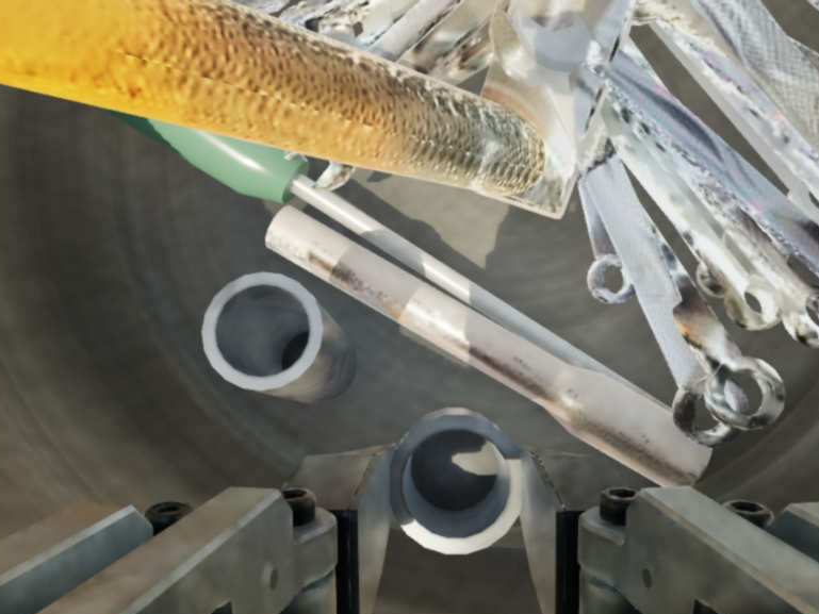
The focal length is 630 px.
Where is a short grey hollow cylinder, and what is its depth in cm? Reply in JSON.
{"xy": [438, 485], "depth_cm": 14.3}
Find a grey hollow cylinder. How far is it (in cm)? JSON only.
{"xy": [246, 345], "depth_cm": 16.3}
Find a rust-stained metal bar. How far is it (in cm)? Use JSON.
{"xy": [592, 418], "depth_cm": 19.8}
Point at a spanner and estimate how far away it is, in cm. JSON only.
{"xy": [591, 158], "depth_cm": 18.4}
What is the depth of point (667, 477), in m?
0.199
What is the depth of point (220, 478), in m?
0.184
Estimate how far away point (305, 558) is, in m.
0.069
